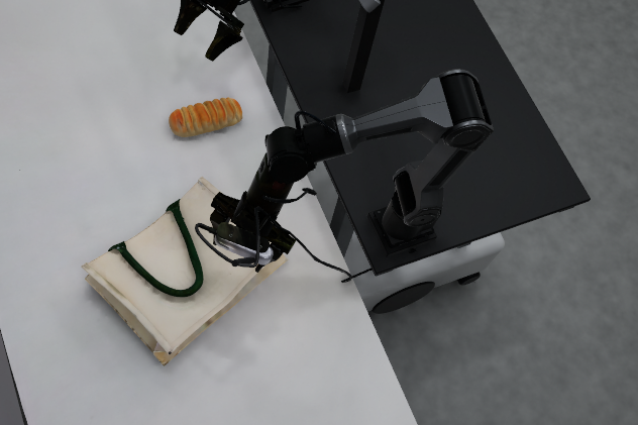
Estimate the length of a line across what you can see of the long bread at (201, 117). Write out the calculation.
True size ≈ 15.3 cm
Edges: (169, 125), (241, 109)
Size in pixels = √((241 − 169)² + (125 − 109)²) = 74 px
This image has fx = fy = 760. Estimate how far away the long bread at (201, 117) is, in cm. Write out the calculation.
Distance = focal length × true size / size in pixels = 760 × 15.3 / 74 = 157.1 cm
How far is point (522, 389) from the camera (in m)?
2.211
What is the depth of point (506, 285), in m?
2.339
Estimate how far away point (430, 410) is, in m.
2.162
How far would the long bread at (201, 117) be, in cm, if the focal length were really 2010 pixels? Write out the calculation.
Distance = focal length × true size / size in pixels = 2010 × 15.3 / 74 = 415.6 cm
